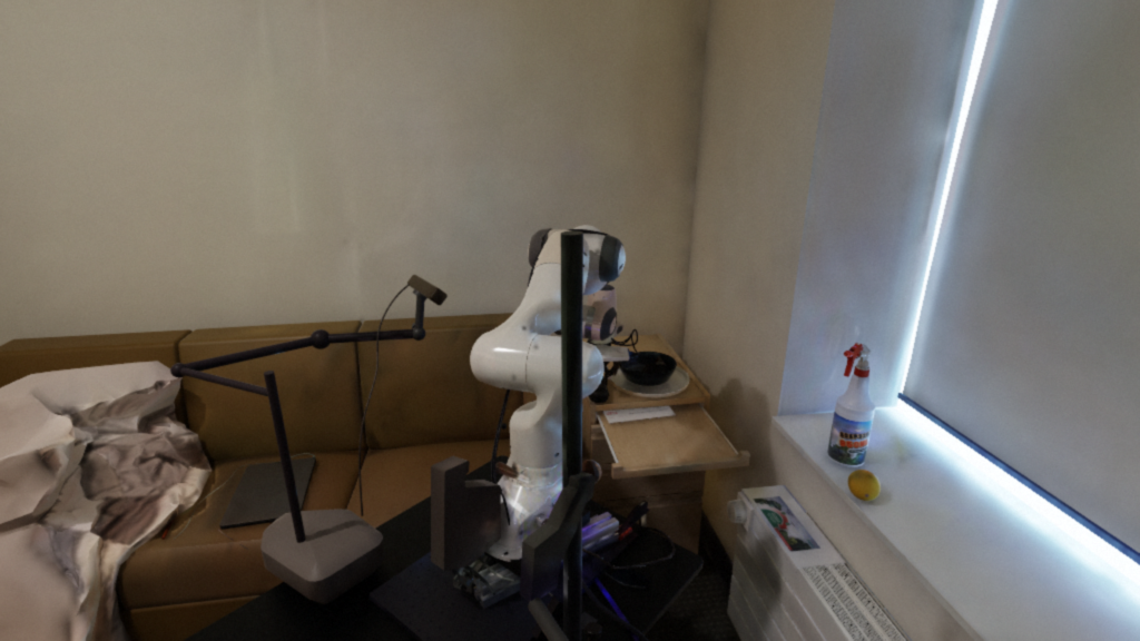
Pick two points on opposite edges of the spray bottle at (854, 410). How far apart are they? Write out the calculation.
True size ≈ 22.8 cm
Edges: (843, 466), (861, 377)
Size in pixels = √((861 - 843)² + (466 - 377)²) = 91 px
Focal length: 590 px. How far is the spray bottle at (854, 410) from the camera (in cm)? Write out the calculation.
Distance = focal length × true size / size in pixels = 590 × 22.8 / 91 = 147.8 cm
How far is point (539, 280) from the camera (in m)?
1.149
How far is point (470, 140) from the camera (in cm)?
206.1
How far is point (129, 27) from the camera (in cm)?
180.5
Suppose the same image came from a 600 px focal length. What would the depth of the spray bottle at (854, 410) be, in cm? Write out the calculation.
Distance = focal length × true size / size in pixels = 600 × 22.8 / 91 = 150.3 cm
